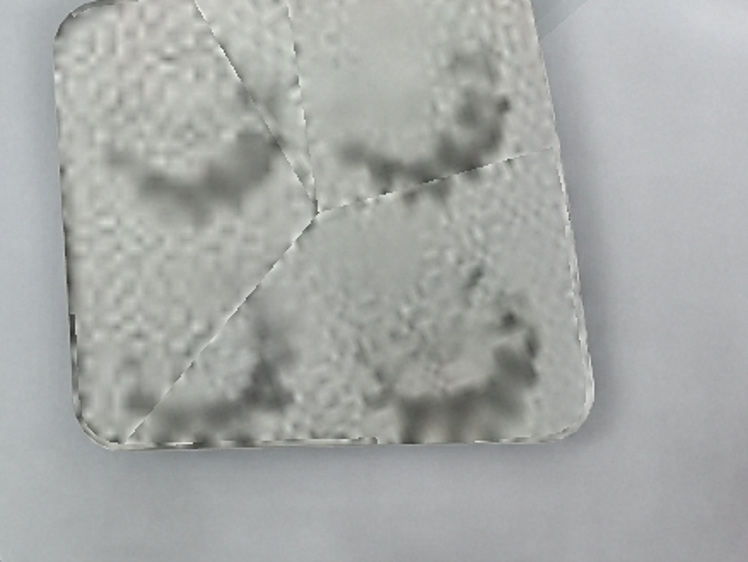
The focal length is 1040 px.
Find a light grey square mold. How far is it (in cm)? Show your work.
Position in the image: (364, 282)
Edges: (61, 223), (566, 193)
Size in pixels = √((566 - 61)² + (223 - 193)²) = 506 px
True size ≈ 7.8 cm
Distance = focal length · true size / size in pixels = 1040 · 7.8 / 506 = 16.0 cm
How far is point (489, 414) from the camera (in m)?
0.158
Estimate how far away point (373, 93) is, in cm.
16.1
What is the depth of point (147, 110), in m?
0.162
